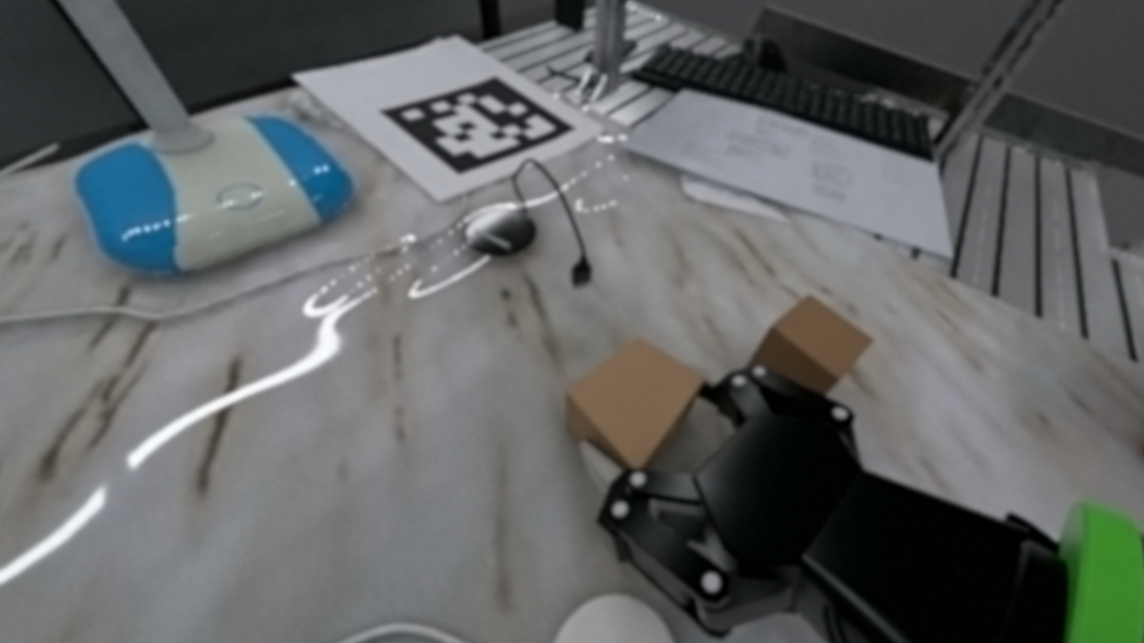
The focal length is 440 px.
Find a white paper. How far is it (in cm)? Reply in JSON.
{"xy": [419, 121], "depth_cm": 49.6}
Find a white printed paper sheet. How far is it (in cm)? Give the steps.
Position in the image: (860, 183)
Edges: (635, 131), (945, 208)
Apparent span = √((945 - 635)² + (208 - 131)²) = 319 px
Real span ≈ 37.0 cm
Depth = focal length · real span / apparent span = 440 · 37.0 / 319 = 51.0 cm
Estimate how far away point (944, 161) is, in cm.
61.5
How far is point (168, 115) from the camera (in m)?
0.345
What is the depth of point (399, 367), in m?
0.301
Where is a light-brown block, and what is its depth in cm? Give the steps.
Position in the image: (605, 407)
Edges: (599, 446), (660, 349)
Apparent span = √((660 - 599)² + (446 - 349)²) = 115 px
Real span ≈ 6.7 cm
Depth = focal length · real span / apparent span = 440 · 6.7 / 115 = 25.6 cm
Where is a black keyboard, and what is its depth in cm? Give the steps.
Position in the image: (875, 121)
Edges: (644, 61), (930, 141)
Apparent span = √((930 - 644)² + (141 - 61)²) = 297 px
Real span ≈ 41.3 cm
Depth = focal length · real span / apparent span = 440 · 41.3 / 297 = 61.2 cm
